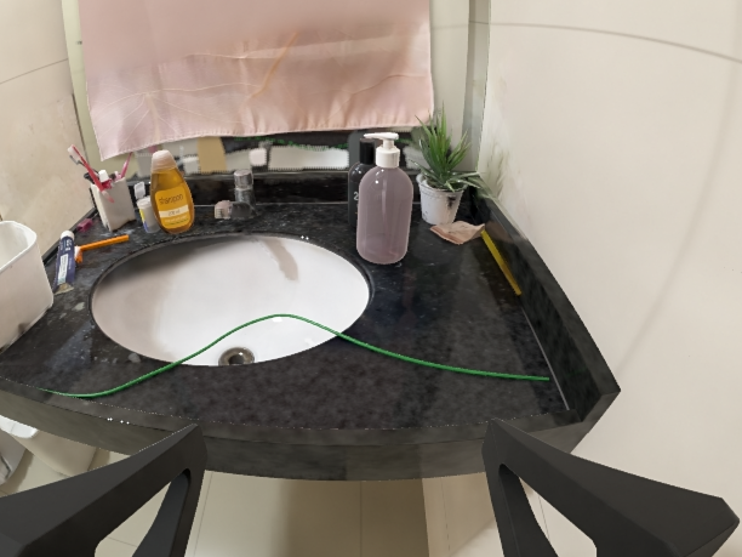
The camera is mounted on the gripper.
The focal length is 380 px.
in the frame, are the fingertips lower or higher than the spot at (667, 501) Higher
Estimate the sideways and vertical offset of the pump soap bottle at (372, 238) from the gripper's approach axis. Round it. 4 cm to the right, then 3 cm down
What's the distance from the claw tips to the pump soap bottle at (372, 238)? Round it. Approximately 41 cm
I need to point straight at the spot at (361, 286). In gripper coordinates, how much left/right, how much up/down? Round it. 3 cm to the right, then 10 cm down
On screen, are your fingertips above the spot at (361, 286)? No
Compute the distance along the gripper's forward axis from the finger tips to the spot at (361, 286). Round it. Approximately 41 cm
